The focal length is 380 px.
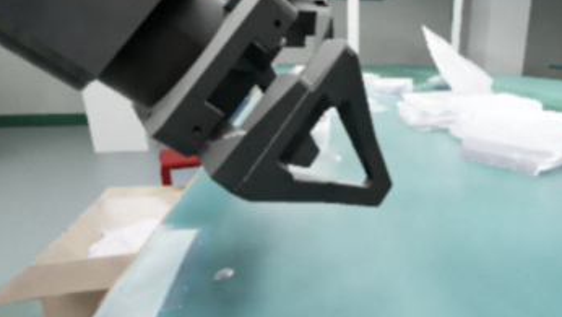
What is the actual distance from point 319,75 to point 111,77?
7.5cm

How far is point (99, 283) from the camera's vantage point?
0.941 metres

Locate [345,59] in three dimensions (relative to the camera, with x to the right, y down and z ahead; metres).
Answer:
(0.024, -0.035, 0.134)

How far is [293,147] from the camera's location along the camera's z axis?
145 millimetres

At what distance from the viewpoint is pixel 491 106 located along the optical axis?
1.328 ft

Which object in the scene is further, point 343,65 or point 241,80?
point 241,80

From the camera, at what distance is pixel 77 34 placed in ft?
0.425

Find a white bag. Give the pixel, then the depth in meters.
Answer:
[518, 119], 0.334 meters

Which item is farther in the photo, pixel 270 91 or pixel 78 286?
pixel 78 286

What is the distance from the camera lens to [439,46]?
57.0cm

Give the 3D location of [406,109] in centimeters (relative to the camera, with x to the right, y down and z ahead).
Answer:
(21.4, -8.1, 60.0)

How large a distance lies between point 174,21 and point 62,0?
31 mm

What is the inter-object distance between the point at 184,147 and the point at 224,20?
0.181 feet

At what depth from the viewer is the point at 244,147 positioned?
129mm

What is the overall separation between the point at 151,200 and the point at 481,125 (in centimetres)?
128.2

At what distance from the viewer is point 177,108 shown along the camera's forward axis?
0.130 metres

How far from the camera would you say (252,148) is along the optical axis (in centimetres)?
13.0

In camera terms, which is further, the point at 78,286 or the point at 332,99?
the point at 78,286
